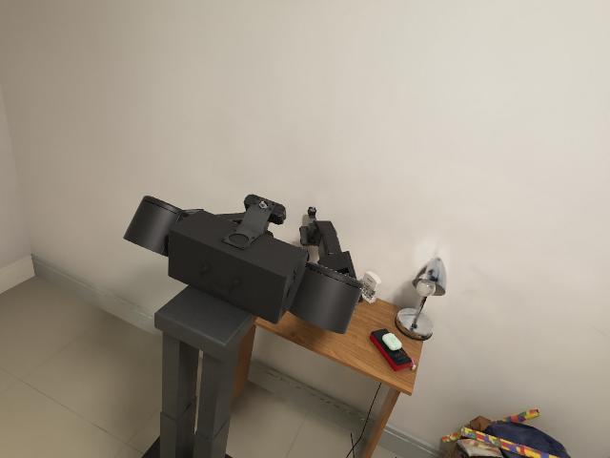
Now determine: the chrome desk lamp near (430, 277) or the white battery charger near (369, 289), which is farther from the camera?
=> white battery charger
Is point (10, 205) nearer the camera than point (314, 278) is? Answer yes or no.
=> no
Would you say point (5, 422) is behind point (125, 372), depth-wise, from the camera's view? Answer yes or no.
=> no
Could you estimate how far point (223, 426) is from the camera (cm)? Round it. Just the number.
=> 90
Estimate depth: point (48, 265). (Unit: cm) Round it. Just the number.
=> 238
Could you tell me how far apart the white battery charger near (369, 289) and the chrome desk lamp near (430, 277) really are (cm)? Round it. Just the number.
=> 35
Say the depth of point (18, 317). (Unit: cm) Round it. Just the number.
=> 218
